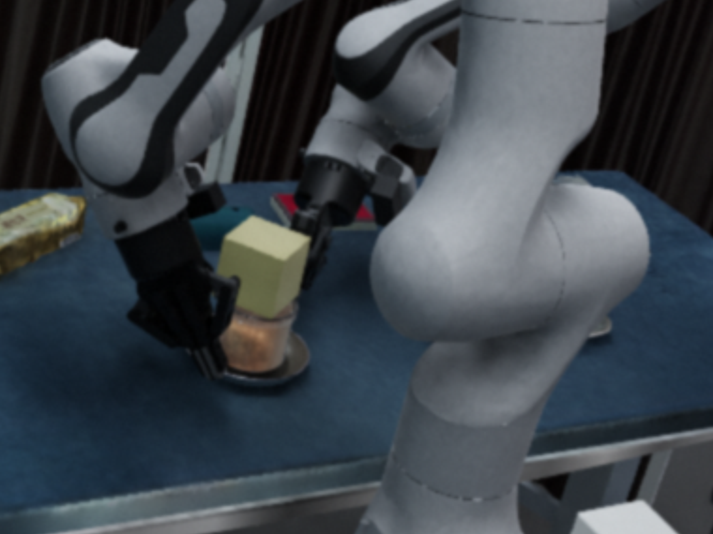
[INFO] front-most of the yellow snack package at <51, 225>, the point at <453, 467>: the point at <453, 467>
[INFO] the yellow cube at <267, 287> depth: 1.61 m
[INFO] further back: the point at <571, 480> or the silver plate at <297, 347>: the point at <571, 480>
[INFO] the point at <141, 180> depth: 1.36 m
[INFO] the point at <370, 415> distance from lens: 1.63 m
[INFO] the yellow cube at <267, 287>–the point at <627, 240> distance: 0.48 m
